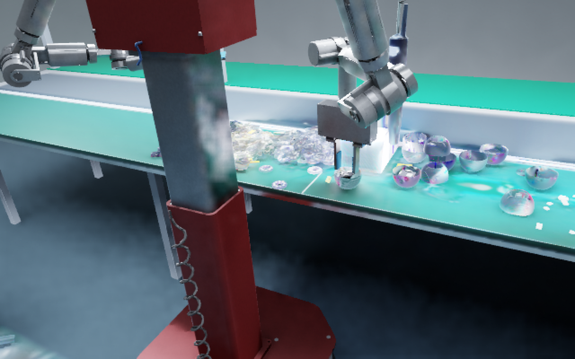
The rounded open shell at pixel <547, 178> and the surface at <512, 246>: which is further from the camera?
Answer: the rounded open shell at pixel <547, 178>
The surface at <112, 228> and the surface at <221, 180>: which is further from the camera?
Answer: the surface at <112, 228>
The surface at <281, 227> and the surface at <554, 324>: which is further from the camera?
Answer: the surface at <281, 227>
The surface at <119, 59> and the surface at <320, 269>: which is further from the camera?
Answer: the surface at <320, 269>
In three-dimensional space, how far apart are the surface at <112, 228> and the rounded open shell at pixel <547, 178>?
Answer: approx. 220 cm
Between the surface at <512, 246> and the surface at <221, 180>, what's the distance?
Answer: approx. 65 cm
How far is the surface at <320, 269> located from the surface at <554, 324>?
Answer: approx. 97 cm
